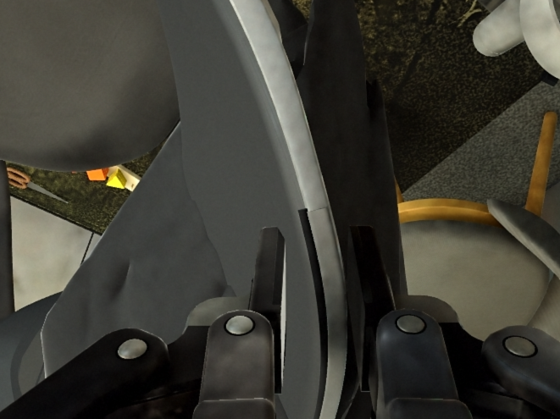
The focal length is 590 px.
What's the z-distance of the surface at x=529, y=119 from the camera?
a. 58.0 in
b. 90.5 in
a
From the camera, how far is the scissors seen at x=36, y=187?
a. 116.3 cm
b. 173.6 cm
b
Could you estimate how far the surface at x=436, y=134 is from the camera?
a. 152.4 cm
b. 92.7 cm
a
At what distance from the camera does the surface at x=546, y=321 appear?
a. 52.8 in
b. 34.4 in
a
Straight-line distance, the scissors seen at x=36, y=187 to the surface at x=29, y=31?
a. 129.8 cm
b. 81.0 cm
a
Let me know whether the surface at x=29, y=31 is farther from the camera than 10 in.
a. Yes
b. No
a
